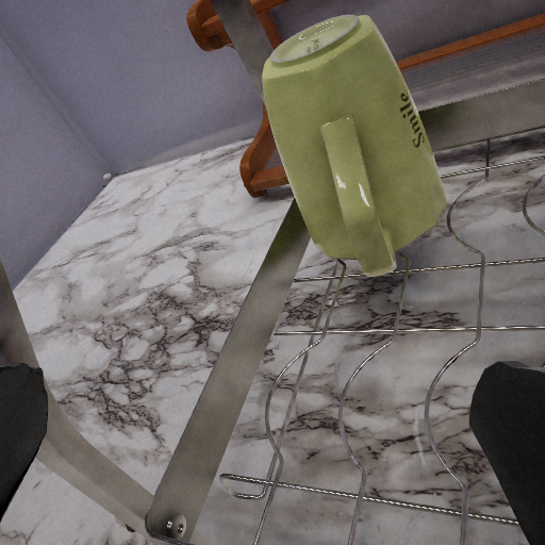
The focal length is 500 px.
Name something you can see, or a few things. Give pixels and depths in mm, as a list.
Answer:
- light green cup (318, 125): 237 mm
- metal dish rack (157, 518): 192 mm

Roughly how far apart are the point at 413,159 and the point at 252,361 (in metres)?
0.133

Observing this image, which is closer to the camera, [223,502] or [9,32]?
[223,502]

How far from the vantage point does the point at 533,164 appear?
36.1 centimetres

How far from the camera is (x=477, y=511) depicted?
0.698ft

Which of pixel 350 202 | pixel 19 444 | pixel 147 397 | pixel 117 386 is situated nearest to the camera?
pixel 19 444

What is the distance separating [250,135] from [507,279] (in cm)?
47.5

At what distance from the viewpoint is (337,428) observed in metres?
0.273

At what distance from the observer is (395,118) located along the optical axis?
0.242 m

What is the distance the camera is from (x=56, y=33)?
0.682 metres

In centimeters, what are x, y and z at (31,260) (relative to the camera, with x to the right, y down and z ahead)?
(-34.8, -1.8, 71.7)

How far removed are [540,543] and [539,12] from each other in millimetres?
553

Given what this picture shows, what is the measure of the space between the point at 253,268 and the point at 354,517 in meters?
0.262

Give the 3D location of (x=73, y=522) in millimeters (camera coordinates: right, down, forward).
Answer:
(-123, 155, 308)

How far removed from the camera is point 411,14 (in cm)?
52.5

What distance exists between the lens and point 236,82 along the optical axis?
25.34 inches

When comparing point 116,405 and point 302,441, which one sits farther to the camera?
point 116,405

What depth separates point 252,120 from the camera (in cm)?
67.6
